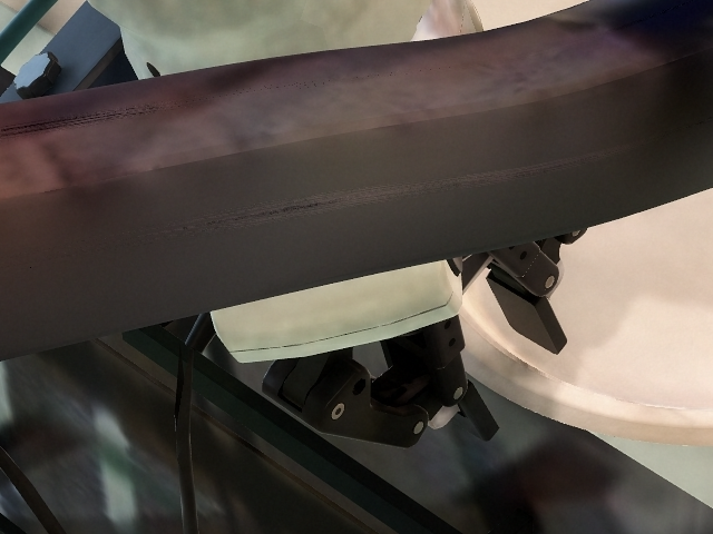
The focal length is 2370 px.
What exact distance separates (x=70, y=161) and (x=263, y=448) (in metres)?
0.77

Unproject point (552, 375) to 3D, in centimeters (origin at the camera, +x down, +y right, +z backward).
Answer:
(3.8, 6.9, -83.3)

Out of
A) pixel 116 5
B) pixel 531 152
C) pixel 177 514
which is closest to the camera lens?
pixel 531 152

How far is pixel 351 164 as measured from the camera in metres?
0.32

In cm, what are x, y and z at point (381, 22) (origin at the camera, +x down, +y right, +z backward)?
(-6.1, 0.6, -59.5)

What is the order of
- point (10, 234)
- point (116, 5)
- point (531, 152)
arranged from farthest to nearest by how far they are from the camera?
point (116, 5)
point (531, 152)
point (10, 234)

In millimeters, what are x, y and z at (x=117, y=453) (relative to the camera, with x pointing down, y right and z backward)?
(93, -119, -1186)

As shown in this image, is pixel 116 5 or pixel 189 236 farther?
pixel 116 5

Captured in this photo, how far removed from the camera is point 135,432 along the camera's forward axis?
1.16m

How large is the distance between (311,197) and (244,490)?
0.80 metres

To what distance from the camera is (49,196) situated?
11.93 inches

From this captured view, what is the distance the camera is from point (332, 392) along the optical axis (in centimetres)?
71.1

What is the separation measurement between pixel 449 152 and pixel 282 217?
2.4cm

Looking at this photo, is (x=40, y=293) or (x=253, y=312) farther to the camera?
(x=253, y=312)

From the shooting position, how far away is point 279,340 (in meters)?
0.61

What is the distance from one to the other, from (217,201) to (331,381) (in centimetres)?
40.3

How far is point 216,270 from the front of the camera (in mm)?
320

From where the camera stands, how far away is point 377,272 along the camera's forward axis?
1.085ft

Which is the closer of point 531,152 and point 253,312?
point 531,152

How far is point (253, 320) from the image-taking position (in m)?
0.61

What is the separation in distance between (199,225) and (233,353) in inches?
11.90

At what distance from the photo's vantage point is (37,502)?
0.76 meters
